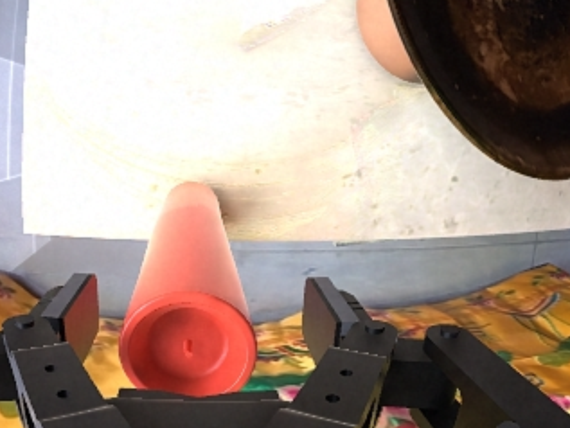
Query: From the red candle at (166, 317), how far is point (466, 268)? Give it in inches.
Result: 36.5 inches
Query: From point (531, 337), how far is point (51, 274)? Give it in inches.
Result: 34.1 inches
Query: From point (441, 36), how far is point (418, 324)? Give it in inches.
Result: 26.0 inches
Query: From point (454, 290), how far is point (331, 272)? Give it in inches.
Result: 11.4 inches
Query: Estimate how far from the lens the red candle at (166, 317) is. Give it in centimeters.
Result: 12.4 centimeters
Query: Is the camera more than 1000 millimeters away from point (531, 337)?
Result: no
